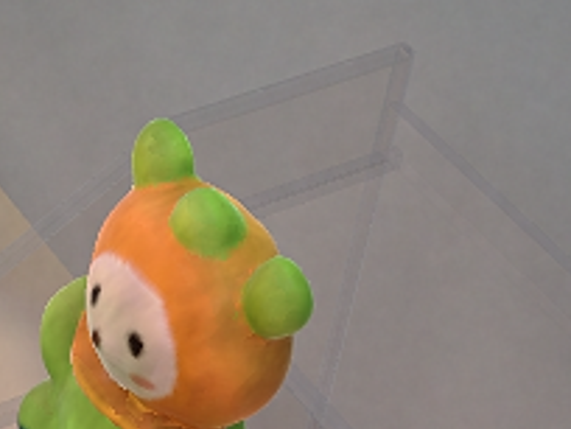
Where along the depth axis is point (x=197, y=284), counting from the camera? Give it in centimetres. Roughly is fine. Return JSON.
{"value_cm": 23}
Give the depth of point (x=104, y=382) relative to the camera. Give it in centimetres. Roughly is fine. Return JSON.
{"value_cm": 24}
How far from the camera would you say point (x=130, y=357) is? Give it in centimetres. Roughly is fine. Return JSON.
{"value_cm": 23}
Distance, point (x=57, y=301) to point (x=286, y=323)? Give it in centimetres. Roughly is fine. Return JSON.
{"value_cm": 5}
What is the distance between the camera and point (x=286, y=323)? Give it in centimetres. Roughly is fine. Return JSON.
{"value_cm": 23}
Tell me the distance from the viewpoint to point (x=57, y=301). Give it in centimetres. Roughly is fine. Return JSON.
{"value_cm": 26}
How far does point (x=267, y=371) lie from the point of view of this shot? Give it in centimetres. Roughly is fine. Return JSON.
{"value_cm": 23}
